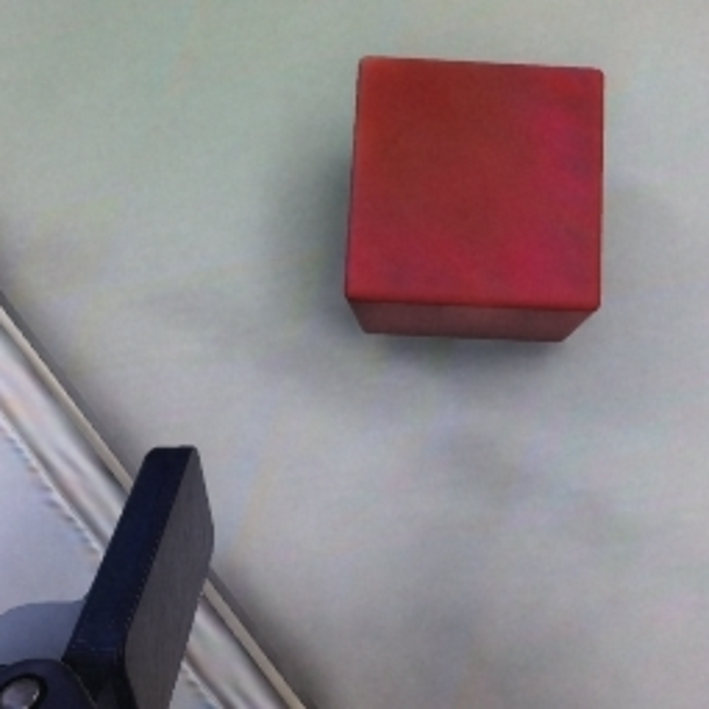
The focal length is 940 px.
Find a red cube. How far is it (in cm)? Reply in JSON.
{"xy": [443, 140], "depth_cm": 18.6}
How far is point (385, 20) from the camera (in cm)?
24.3
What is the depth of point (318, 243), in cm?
23.3
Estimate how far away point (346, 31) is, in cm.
24.2
